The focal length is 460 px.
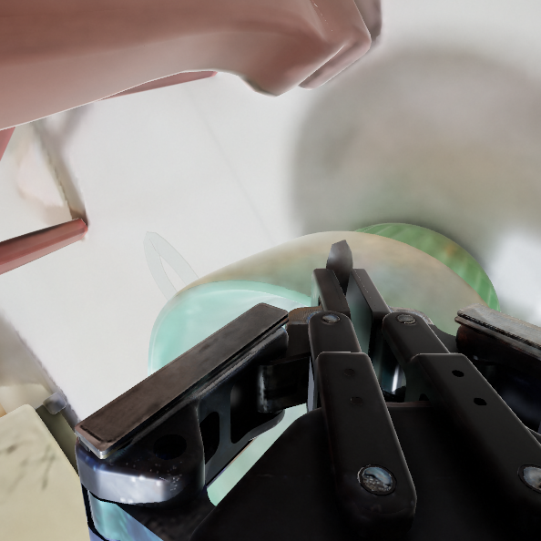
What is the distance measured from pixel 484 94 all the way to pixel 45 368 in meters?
1.03

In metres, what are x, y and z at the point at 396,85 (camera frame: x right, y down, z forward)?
(0.108, -0.159, 0.390)

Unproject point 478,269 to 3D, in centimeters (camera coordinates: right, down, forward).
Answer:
(17.6, -0.2, 39.7)

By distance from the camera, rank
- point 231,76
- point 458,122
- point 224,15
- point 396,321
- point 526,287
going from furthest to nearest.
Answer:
1. point 231,76
2. point 526,287
3. point 458,122
4. point 224,15
5. point 396,321

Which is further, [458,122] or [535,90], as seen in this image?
[458,122]

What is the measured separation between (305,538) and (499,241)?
1.258 ft

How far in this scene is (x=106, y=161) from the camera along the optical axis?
2.099ft

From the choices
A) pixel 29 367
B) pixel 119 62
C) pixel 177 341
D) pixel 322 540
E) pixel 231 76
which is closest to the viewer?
pixel 322 540

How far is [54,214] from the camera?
76.9 cm

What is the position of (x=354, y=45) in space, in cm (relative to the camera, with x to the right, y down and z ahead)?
(6.5, -17.6, 35.2)

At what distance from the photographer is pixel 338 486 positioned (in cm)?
7.2

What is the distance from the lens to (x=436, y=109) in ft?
1.25

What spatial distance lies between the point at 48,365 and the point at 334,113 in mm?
892

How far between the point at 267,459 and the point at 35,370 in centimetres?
115.1

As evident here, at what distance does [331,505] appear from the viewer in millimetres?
75

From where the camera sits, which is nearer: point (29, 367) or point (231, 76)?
point (231, 76)

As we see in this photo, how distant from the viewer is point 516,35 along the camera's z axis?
0.33 meters

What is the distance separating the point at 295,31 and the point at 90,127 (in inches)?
17.40

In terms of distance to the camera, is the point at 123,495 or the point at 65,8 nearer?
the point at 123,495

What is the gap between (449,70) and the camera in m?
0.36

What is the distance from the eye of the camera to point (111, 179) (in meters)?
0.65

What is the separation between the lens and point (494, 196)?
0.38 meters

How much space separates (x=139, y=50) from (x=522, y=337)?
0.18 meters
